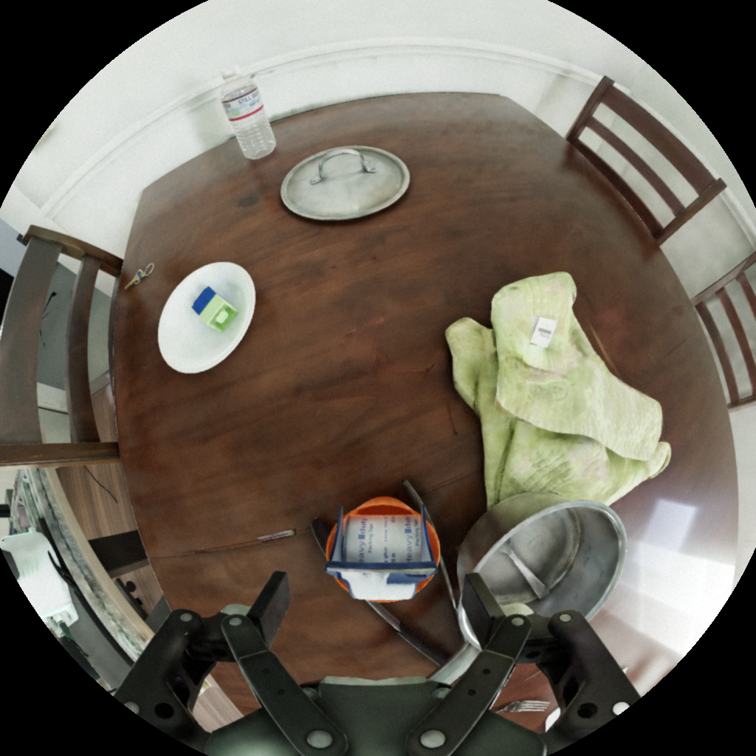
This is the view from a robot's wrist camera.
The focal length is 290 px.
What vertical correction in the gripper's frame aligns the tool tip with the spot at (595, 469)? up 24mm
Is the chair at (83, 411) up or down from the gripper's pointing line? up
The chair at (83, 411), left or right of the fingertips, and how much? left 422mm
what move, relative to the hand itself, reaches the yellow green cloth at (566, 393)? right 164mm, up 96mm, forward 81mm
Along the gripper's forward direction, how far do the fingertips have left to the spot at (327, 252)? 181mm
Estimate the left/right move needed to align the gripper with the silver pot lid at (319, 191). left 82mm
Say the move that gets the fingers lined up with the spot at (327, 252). left 61mm, up 267mm
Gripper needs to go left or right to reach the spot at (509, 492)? right
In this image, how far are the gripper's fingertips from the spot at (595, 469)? 218mm
